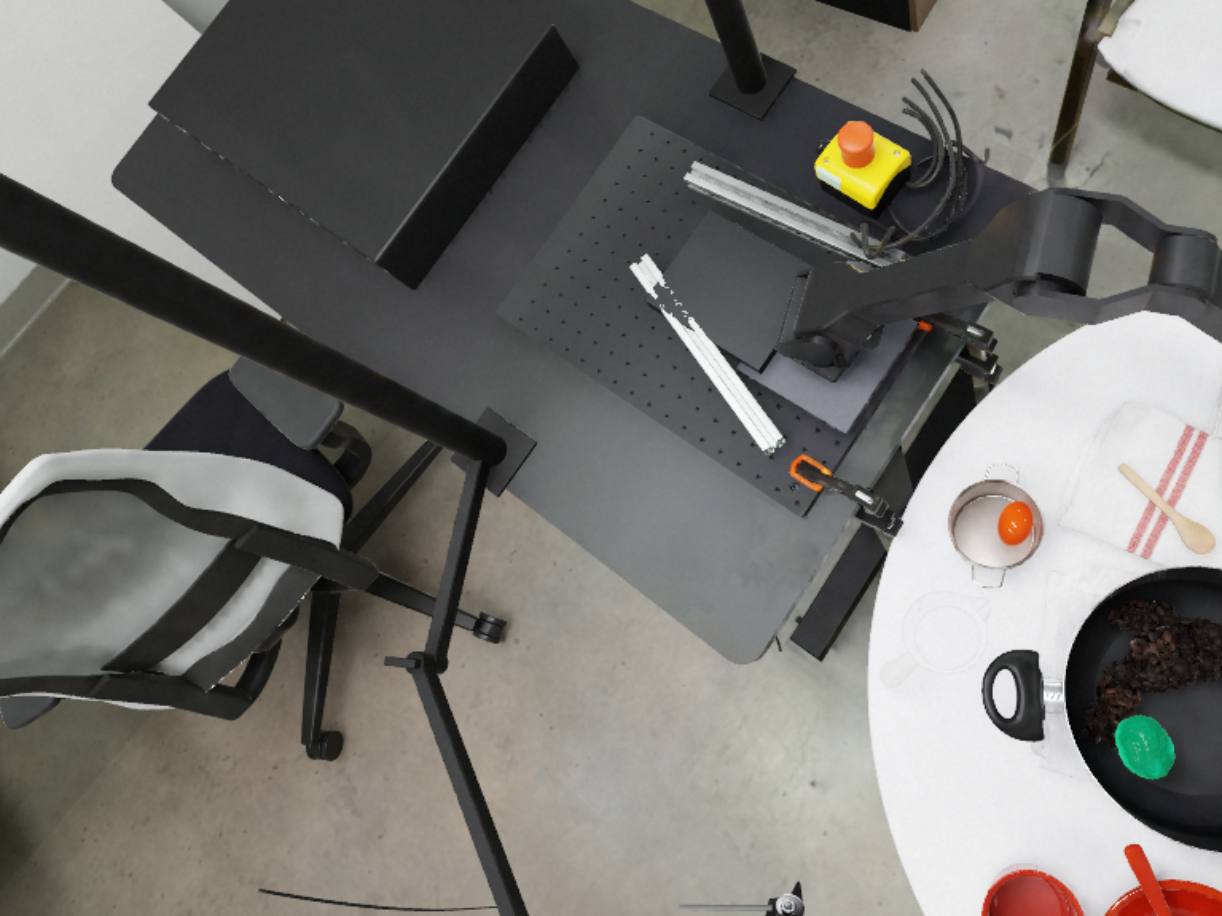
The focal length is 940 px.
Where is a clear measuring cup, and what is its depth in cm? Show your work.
Position in the image: (948, 642)
Edges: (924, 594), (943, 675)
Size in the image = √((943 − 924)² + (675 − 594)²) = 83 px
Actual size ≈ 8.7 cm
Distance from the camera = focal length × actual size ÷ size in the image = 940 × 8.7 ÷ 83 = 98.5 cm
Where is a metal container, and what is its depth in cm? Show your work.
Position in the image: (974, 502)
Edges: (961, 558), (1028, 491)
Size in the image = √((1028 − 961)² + (558 − 491)²) = 95 px
Actual size ≈ 9.8 cm
Distance from the camera = focal length × actual size ÷ size in the image = 940 × 9.8 ÷ 95 = 97.0 cm
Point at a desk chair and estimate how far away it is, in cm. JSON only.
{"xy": [123, 547], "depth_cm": 122.8}
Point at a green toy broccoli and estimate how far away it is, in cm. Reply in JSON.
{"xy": [1143, 754], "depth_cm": 85.4}
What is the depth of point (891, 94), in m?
2.015
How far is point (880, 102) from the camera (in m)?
2.017
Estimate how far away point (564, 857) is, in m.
1.720
